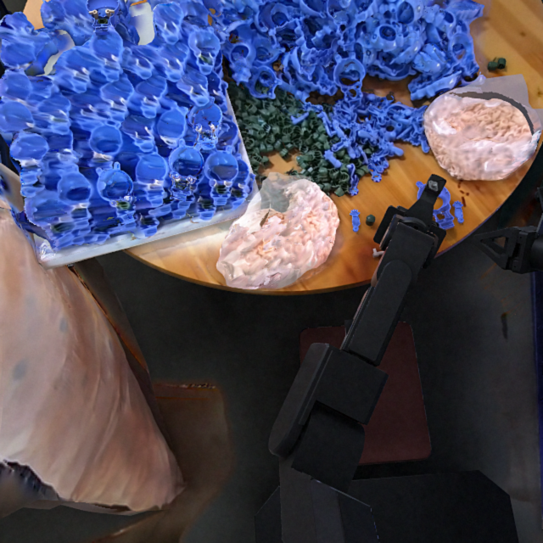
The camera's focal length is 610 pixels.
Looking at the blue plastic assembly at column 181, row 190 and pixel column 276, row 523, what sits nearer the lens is the blue plastic assembly at column 181, row 190.
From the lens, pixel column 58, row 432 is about 1.151 m away.
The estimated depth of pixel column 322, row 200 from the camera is 1.119 m.
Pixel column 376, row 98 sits 1.239 m from the camera.
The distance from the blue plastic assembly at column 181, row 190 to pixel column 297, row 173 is 0.229 m.
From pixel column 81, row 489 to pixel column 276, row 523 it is 0.448 m.
